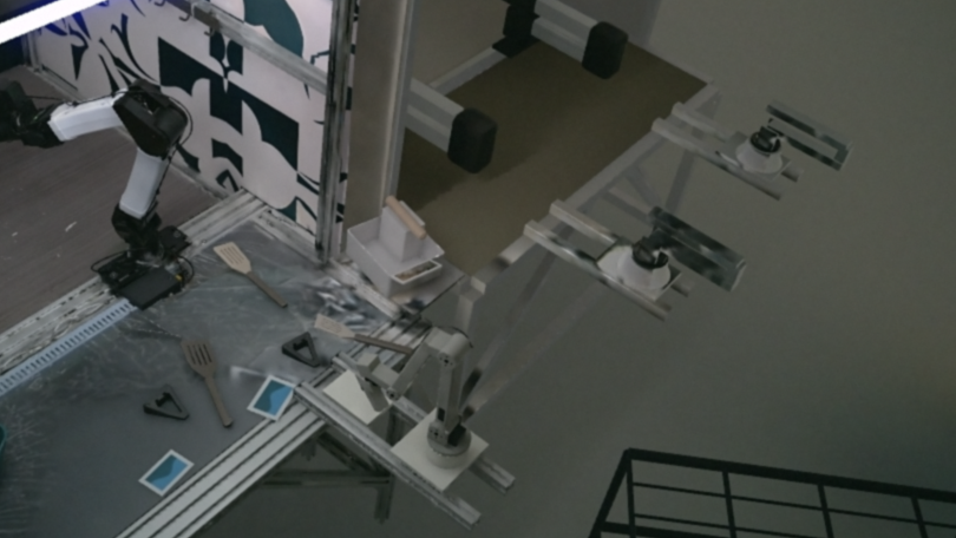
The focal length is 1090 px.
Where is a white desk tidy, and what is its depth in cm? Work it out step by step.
Location: (399, 271)
Opposite edges: (367, 221), (422, 283)
Apparent span = sqrt((422 - 367)^2 + (283 - 221)^2) = 83 px
Physical span: about 18.9 cm
Depth = focal length * physical span / apparent span = 1090 * 18.9 / 83 = 248.2 cm
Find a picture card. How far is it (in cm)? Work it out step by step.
Location: (179, 466)
Opposite edges: (150, 488), (182, 456)
Apparent span = sqrt((182 - 150)^2 + (488 - 456)^2) = 45 px
Physical span: about 8.2 cm
Depth = focal length * physical span / apparent span = 1090 * 8.2 / 45 = 198.6 cm
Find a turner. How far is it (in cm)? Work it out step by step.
Location: (325, 325)
Opposite edges: (316, 320), (409, 355)
Apparent span = sqrt((409 - 316)^2 + (355 - 320)^2) = 99 px
Physical span: about 20.5 cm
Depth = focal length * physical span / apparent span = 1090 * 20.5 / 99 = 225.7 cm
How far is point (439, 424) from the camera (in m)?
1.96
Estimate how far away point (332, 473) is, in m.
2.42
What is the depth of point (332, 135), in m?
2.17
